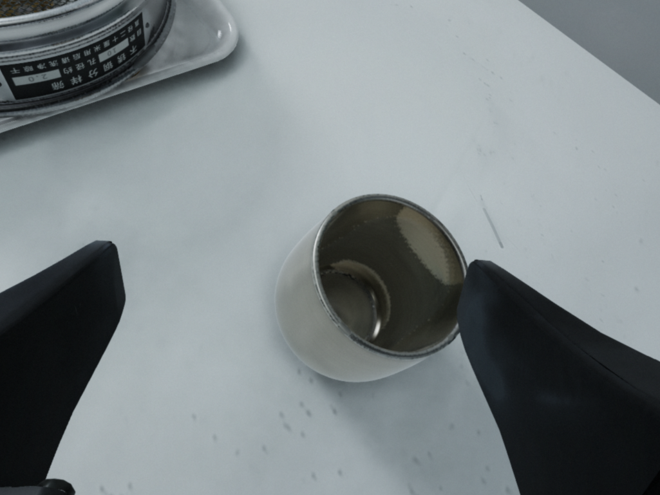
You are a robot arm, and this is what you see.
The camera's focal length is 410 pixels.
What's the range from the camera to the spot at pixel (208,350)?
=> 20.0 centimetres
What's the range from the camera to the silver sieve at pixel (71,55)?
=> 19.0 centimetres
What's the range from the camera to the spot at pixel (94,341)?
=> 10.2 centimetres
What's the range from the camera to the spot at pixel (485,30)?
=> 38.2 centimetres
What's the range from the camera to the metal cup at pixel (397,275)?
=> 21.7 centimetres
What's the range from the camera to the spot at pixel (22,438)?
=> 7.6 centimetres
